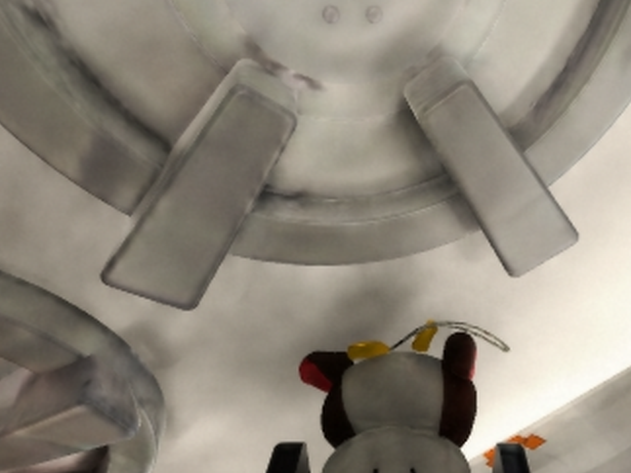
Prompt: Between the spot at (x=274, y=472) and the spot at (x=231, y=186), which is further from where the shot was taken?
Response: spot at (x=274, y=472)

Prompt: Between the spot at (x=38, y=270) and the spot at (x=104, y=86), which is further from where the shot was taken?
Response: spot at (x=38, y=270)

Prompt: Between the spot at (x=499, y=368) and the spot at (x=75, y=303), which is further from where the shot was taken?
Response: spot at (x=499, y=368)

